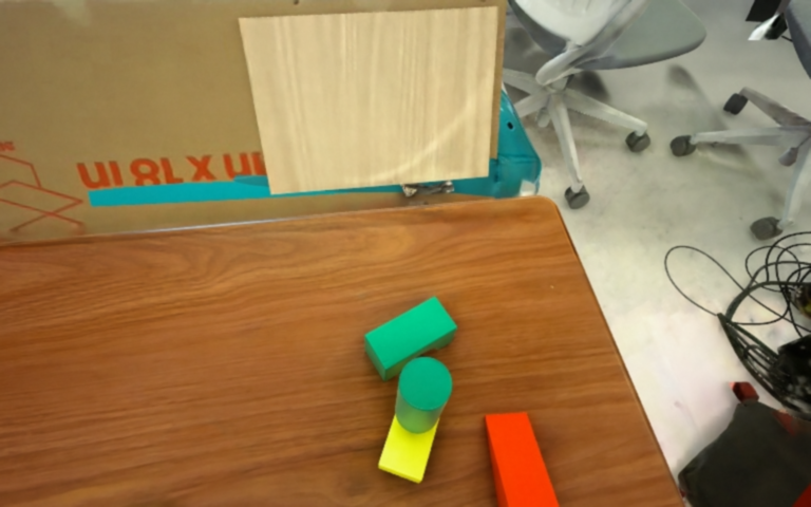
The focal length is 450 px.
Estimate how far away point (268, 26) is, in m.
0.37
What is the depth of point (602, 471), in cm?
30.2
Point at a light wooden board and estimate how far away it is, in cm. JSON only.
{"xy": [359, 108], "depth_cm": 41.0}
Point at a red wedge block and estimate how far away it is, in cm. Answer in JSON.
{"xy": [504, 439], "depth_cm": 30.0}
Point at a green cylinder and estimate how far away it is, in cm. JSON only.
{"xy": [416, 409], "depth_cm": 24.4}
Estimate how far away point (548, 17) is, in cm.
103.7
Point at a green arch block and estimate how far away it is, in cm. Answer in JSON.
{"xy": [436, 327], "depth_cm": 31.9}
